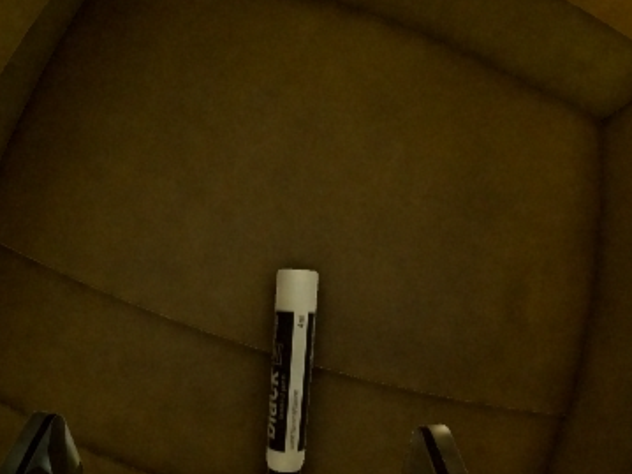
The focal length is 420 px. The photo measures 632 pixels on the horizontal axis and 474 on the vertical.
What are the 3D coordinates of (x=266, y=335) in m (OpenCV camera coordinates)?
(-0.022, 0.046, 0.188)

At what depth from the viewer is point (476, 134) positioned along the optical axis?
0.223 metres

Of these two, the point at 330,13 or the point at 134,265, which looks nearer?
the point at 134,265

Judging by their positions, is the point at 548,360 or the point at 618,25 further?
the point at 548,360

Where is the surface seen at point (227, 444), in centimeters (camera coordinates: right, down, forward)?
(-4.0, 10.1, 18.1)

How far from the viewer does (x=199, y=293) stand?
0.611 ft

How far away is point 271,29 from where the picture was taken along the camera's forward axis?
0.214 m

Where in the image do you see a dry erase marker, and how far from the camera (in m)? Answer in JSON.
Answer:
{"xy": [286, 397], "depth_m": 0.171}

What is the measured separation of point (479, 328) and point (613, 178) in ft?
0.449

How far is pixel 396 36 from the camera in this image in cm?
22.6

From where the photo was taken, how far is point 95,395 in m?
0.174

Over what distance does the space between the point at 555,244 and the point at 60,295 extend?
27.3 cm

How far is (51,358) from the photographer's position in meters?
0.173

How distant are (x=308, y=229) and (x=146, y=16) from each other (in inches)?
6.10

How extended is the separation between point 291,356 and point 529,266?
0.141 m

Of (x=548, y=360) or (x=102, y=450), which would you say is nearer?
(x=102, y=450)

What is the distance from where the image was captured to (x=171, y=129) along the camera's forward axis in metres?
0.196

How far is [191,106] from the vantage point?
199mm
